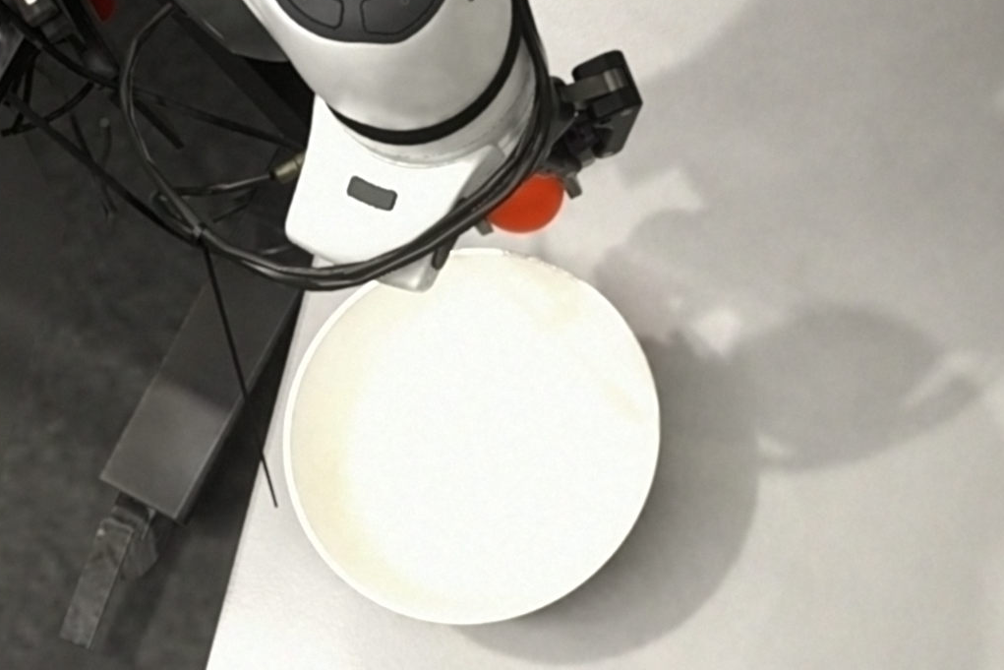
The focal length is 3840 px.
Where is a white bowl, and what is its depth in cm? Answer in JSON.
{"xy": [457, 392], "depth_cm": 183.8}
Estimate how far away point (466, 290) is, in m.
1.812
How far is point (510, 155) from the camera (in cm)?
152.3
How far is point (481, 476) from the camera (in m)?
1.832
